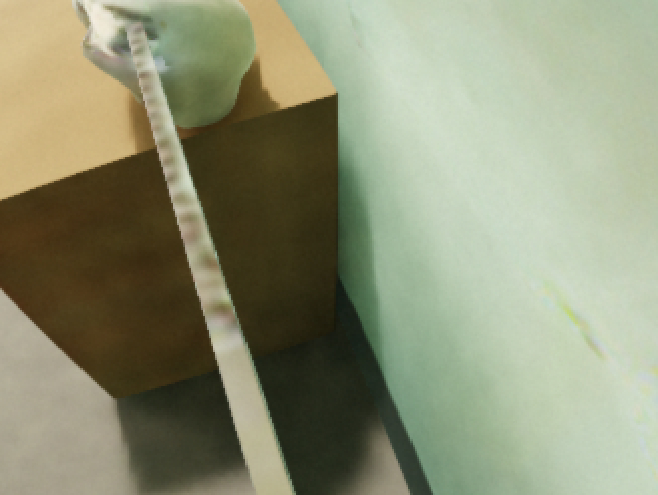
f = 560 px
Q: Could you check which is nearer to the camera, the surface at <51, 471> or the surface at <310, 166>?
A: The surface at <310, 166> sits closer.
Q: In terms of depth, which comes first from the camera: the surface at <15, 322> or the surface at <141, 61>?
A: The surface at <141, 61> is closer.
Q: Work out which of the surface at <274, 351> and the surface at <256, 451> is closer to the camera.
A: The surface at <256, 451> is closest.
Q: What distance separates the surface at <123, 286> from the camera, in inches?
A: It's roughly 16.5 inches from the lens.
